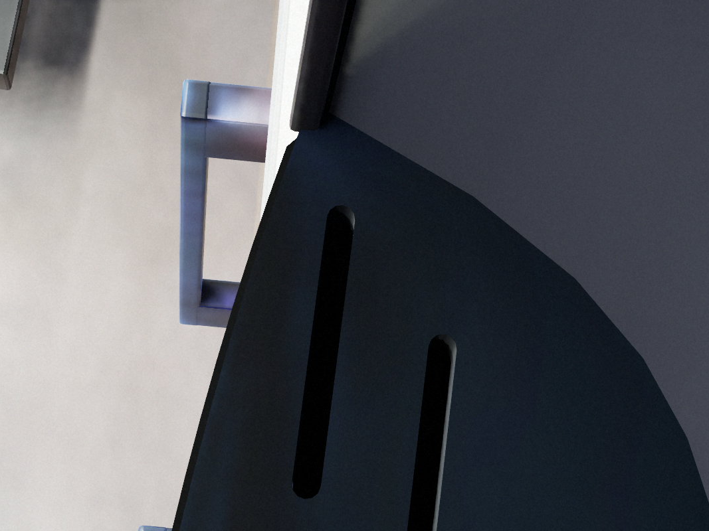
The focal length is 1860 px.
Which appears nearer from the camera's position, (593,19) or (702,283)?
(593,19)

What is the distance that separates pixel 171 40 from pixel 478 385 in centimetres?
99.2

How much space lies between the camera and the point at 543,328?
29.9 cm

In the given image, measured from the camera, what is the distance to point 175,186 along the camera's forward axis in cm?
123.6

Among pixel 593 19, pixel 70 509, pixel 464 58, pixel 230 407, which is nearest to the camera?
pixel 593 19

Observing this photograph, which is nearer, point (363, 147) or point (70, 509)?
point (363, 147)

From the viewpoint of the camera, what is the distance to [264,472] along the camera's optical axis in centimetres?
28.9

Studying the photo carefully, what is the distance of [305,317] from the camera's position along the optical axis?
11.65 inches

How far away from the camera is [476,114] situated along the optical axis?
27.1 centimetres

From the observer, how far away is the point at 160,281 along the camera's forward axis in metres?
1.219

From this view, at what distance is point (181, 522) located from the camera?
286 mm

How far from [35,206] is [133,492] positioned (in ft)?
0.660

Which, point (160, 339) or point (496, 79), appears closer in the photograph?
point (496, 79)

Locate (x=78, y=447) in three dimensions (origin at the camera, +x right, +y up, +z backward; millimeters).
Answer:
(-176, -116, -1186)

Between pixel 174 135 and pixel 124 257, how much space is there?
0.091 meters

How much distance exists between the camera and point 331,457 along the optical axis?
11.43 inches

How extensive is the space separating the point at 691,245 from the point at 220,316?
1.300 feet

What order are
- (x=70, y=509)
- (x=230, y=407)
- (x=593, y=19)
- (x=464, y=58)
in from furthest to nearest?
1. (x=70, y=509)
2. (x=230, y=407)
3. (x=464, y=58)
4. (x=593, y=19)

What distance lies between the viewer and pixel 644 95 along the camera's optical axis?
23.0 cm

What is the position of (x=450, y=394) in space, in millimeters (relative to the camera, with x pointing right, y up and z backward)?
(15, -21, -299)

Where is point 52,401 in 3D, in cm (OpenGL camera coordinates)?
(-19.4, -8.7, -119.2)

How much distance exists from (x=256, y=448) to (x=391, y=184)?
49 mm

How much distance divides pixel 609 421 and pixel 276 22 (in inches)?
28.43
